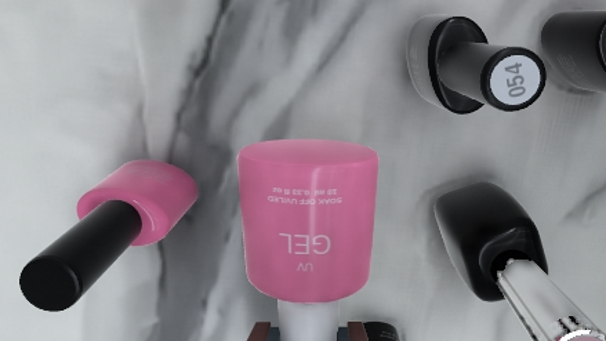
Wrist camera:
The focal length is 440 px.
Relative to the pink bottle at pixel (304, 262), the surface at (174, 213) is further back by 5.7 cm.
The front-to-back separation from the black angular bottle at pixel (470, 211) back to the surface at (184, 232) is 3.7 cm.
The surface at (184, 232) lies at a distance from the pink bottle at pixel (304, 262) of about 10.6 cm.
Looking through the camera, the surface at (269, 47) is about 17.0 cm away.
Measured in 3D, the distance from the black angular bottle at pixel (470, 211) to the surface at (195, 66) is 12.0 cm.
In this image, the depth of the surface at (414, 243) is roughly 19.4 cm.
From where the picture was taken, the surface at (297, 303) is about 11.1 cm away.
